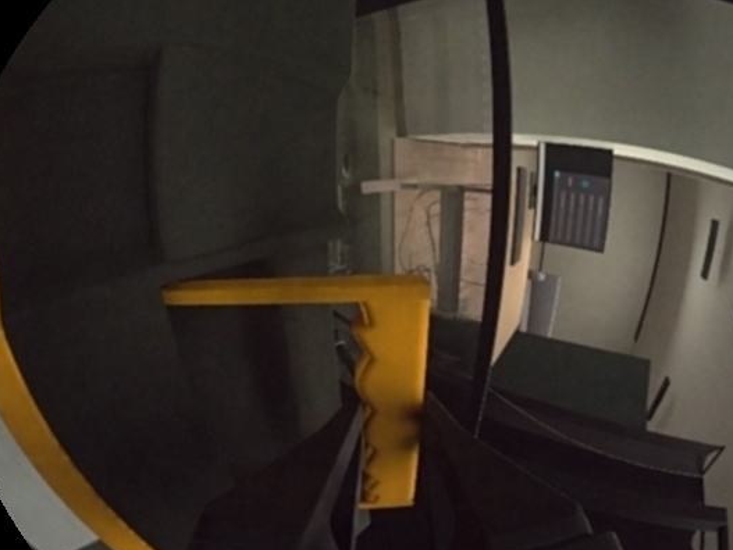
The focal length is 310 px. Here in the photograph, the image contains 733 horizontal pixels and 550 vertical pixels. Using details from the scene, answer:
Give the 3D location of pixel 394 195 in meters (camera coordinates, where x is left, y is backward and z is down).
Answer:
(-0.156, -1.728, -0.461)

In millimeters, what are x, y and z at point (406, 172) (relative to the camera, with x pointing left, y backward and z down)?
(-237, -1787, -621)

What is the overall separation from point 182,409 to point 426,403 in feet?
0.27

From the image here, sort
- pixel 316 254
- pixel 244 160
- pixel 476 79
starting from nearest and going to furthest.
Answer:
pixel 244 160, pixel 316 254, pixel 476 79

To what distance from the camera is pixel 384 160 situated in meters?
1.61

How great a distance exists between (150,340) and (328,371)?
10.4 cm

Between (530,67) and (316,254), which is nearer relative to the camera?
(316,254)

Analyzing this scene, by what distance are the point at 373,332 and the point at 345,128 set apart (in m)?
1.44

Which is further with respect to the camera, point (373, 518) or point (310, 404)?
point (373, 518)

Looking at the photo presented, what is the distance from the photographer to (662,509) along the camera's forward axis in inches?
19.53

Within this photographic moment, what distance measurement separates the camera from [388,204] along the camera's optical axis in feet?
5.62

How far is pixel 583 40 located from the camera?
0.82 meters

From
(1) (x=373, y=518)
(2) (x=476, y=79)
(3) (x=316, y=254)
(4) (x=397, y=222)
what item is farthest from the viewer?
(4) (x=397, y=222)

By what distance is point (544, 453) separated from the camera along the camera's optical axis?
1116 mm

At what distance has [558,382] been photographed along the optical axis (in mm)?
1521

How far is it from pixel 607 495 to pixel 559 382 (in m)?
0.91

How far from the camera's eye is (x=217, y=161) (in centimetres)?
8.3

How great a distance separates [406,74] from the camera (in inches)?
56.89

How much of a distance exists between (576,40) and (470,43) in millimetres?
519

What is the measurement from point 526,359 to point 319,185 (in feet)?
6.60

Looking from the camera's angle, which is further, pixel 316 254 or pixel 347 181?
pixel 347 181

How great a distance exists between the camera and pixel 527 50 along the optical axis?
1.01 meters

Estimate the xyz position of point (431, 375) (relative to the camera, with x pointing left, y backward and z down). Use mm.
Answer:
(-383, -1732, 599)
